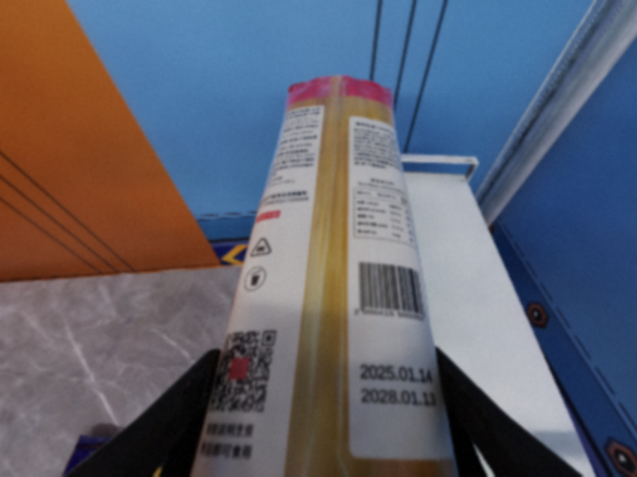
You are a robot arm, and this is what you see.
distance camera the pasta bag @ [302, 394]
Measure in inches. Round it. about 3in
Distance, the pasta bag @ [302, 394] to the spot at pixel [482, 422]? Measure in inches. Round it. about 2in
The spot at pixel [533, 124] is how far from the camera? Measure in inches. Round it. about 15in
How much is the distance from the spot at pixel [388, 60] to the spot at pixel [72, 212]? Measure in inches. Round it. about 23in
how far is it the spot at pixel [473, 416] to the spot at pixel [533, 124]
Measure in inches. Round it. about 19in
In this picture, how far from the camera is the spot at pixel [388, 60]? Measure in inches. Round it. about 13in
In terms of distance from the camera, by what margin does the spot at pixel [72, 212] exceed the spot at pixel [482, 422]? Measure in inches. Round it. about 17in
camera to the spot at pixel [573, 272] distance pls
Measure in inches. Round it. about 14in
